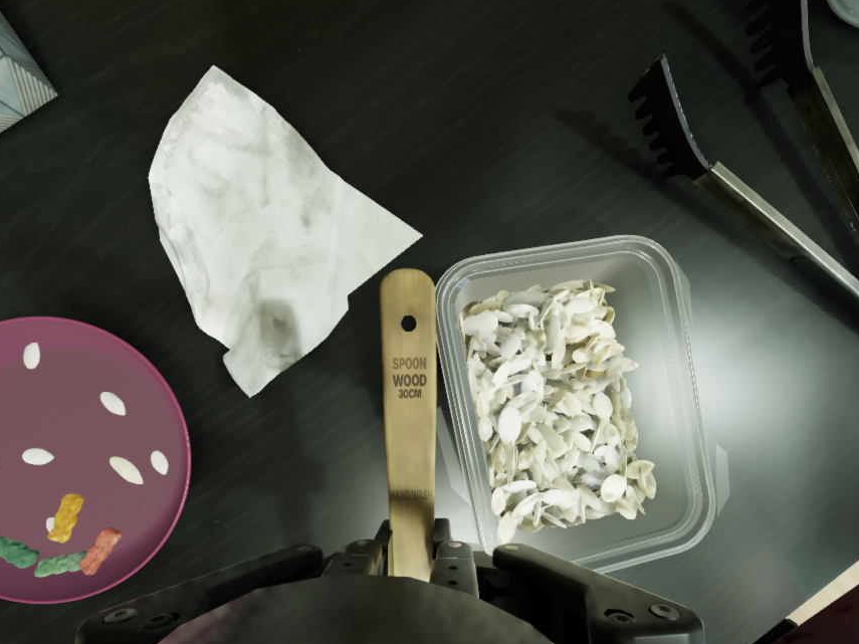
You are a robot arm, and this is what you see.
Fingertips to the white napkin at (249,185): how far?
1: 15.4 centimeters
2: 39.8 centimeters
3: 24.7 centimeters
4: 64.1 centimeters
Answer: 3
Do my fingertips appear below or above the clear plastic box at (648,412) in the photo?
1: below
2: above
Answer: 1
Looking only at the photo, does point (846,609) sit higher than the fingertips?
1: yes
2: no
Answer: 2
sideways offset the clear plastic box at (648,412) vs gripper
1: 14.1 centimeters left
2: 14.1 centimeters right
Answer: 2
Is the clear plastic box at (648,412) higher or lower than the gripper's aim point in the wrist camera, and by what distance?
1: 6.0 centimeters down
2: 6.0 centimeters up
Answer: 2
